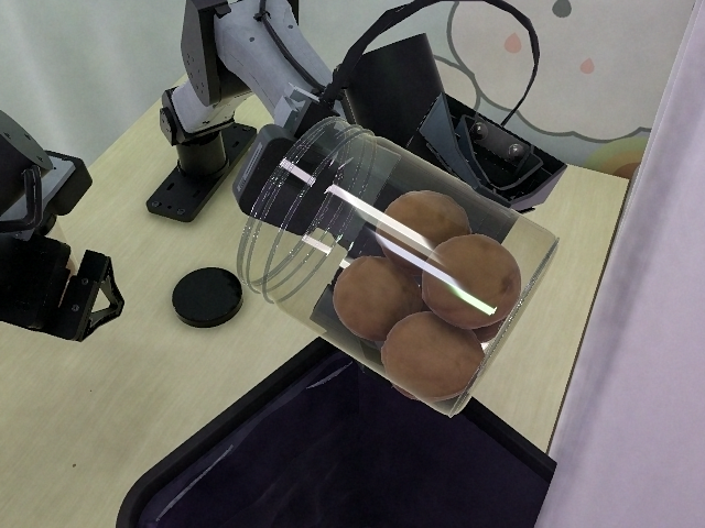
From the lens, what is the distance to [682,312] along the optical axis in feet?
0.493

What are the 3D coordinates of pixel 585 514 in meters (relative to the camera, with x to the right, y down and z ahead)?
(0.063, 0.068, 0.200)

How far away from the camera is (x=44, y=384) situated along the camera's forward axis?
0.809 m

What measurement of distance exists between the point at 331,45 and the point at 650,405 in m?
0.974

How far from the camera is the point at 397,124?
0.422 metres

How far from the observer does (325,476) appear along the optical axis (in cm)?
56.0

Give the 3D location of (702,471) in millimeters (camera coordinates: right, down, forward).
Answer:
(56, 33, 118)

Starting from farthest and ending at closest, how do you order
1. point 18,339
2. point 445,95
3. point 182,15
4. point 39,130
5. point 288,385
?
point 39,130 → point 182,15 → point 18,339 → point 288,385 → point 445,95

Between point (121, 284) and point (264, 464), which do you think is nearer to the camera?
point (264, 464)

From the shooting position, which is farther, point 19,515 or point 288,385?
point 19,515

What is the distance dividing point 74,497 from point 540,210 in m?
0.648

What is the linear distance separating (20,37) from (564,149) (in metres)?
0.983

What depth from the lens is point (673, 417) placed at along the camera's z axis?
13.8 cm

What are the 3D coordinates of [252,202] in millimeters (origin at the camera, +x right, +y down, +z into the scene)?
(-47, -29, 350)

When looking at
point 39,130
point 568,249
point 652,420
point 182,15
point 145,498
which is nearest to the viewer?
point 652,420

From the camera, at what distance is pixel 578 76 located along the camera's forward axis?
3.093 ft

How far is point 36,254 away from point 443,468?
0.326m

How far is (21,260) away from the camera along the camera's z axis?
0.531 m

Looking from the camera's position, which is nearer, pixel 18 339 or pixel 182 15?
pixel 18 339

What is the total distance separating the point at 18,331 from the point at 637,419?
0.827 metres

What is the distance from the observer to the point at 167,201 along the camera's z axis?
0.976 m

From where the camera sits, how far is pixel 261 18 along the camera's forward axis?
1.907ft

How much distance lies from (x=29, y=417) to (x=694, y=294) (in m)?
0.774
